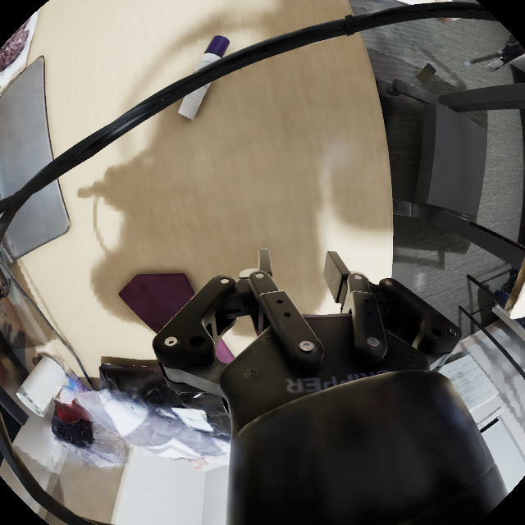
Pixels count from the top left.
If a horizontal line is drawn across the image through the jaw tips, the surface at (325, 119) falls above it.
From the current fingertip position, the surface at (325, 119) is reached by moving 3.2 cm to the right, 11.2 cm up and 6.3 cm forward.
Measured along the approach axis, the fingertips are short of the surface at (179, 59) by 6.3 cm.
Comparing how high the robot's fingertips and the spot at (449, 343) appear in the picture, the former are higher.
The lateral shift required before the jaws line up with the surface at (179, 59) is 10.2 cm to the left.
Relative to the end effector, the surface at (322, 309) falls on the right.
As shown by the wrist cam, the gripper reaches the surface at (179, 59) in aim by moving up.
